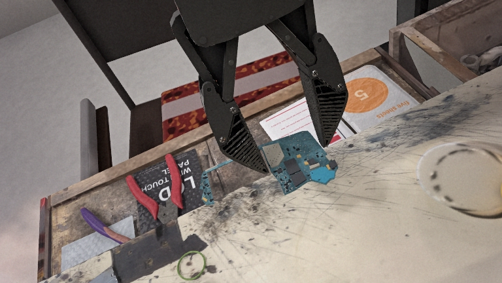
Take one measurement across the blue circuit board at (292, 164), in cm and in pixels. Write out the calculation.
Actual size ≈ 4.9 cm
Opposite edges: (271, 172), (326, 153)
Size in pixels = √((326 - 271)² + (172 - 153)²) = 58 px
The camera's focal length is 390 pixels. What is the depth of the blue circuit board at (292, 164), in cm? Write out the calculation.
Depth = focal length × actual size / size in pixels = 390 × 4.9 / 58 = 32.9 cm
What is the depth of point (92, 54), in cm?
98.2
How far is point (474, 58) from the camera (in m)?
0.652
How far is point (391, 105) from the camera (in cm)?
50.3
